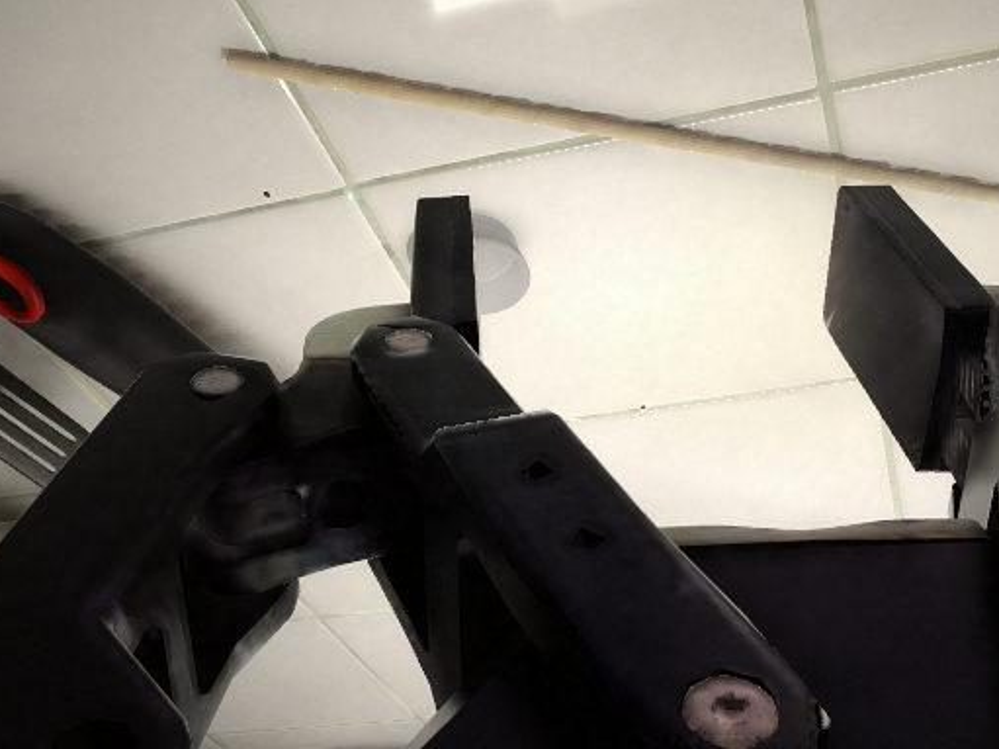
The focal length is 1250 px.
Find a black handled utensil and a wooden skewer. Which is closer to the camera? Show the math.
Black handled utensil: at (36, 284), depth ~ 30.8 cm
Wooden skewer: at (350, 83), depth ~ 27.3 cm
Compare the depths: 27.3 < 30.8
Answer: wooden skewer
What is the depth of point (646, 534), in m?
0.090
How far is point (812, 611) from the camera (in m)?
0.093
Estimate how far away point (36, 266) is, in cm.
30.6
